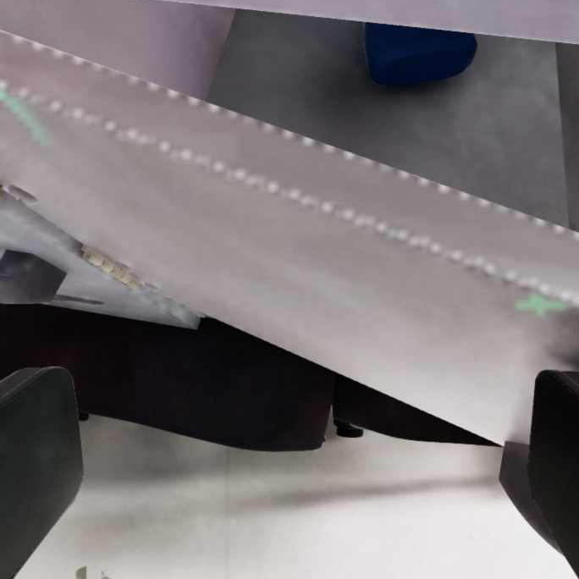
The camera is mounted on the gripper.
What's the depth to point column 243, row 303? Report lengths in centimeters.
13.4 centimeters
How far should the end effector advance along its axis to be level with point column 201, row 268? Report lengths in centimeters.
4.4 centimeters
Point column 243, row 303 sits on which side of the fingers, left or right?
Left
